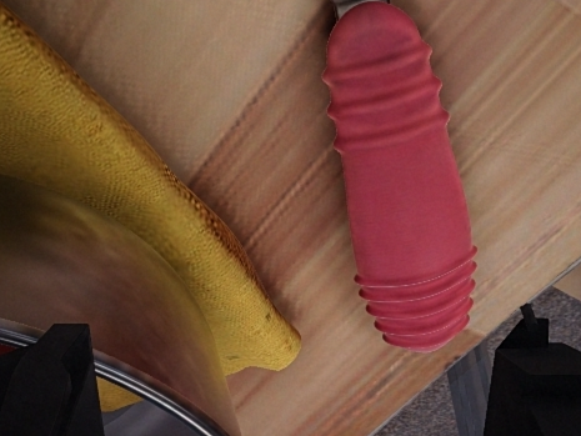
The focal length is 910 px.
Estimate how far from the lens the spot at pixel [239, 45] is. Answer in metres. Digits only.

0.152

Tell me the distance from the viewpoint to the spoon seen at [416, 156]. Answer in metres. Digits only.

0.150

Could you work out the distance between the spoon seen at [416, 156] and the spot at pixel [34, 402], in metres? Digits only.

0.082

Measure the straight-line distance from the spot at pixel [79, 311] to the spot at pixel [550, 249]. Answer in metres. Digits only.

0.100

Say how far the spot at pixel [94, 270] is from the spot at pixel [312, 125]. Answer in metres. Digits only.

0.048

